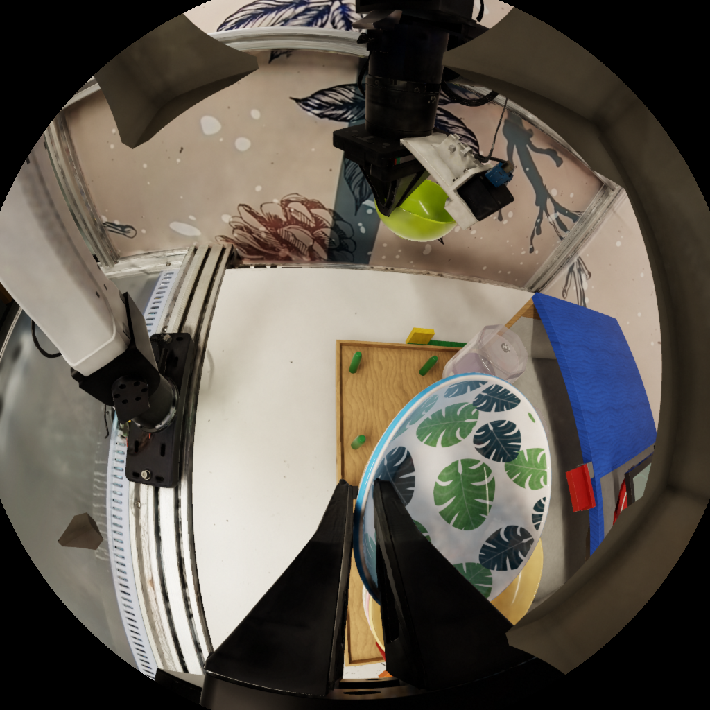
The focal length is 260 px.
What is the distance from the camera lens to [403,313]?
0.41 m

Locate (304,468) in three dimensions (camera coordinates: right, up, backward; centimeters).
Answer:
(-5.8, -13.0, -28.0)

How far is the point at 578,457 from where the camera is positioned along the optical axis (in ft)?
1.03

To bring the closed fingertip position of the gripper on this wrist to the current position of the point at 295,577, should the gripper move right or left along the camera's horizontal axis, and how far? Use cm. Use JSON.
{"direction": "left", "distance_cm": 1.6}

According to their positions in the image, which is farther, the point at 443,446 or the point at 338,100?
the point at 338,100

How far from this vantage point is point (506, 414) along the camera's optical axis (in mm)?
128

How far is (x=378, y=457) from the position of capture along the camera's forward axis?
84 mm

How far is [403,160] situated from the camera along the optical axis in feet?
0.55

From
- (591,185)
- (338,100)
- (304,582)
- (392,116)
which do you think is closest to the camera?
(304,582)

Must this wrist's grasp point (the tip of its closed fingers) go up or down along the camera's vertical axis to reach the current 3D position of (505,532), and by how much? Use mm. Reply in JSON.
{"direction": "down", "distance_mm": 51}

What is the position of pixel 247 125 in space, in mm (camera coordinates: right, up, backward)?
(-151, 321, -249)

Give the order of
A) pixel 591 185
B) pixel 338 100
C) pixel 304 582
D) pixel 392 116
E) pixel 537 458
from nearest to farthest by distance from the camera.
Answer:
1. pixel 304 582
2. pixel 537 458
3. pixel 392 116
4. pixel 338 100
5. pixel 591 185

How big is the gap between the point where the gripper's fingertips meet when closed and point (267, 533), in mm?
226

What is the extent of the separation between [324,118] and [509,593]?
0.64m

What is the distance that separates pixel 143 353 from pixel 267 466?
0.608 feet

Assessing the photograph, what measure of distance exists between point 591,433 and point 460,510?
17.2cm

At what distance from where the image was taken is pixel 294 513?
0.25 metres

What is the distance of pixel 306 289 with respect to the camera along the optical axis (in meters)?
0.41

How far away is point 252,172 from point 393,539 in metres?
0.45

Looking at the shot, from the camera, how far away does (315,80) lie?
20.5cm

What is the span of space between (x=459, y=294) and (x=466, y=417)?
0.38 meters

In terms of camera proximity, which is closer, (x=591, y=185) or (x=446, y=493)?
(x=446, y=493)

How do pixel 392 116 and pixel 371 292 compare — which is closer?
pixel 392 116

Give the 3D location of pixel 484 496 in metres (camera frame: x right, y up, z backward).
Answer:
(0.081, -0.089, -0.136)

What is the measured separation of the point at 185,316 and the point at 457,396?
1.311 ft

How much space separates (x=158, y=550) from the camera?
192 millimetres

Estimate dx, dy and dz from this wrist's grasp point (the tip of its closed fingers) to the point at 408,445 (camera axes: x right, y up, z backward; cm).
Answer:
(2.6, 0.5, -4.2)
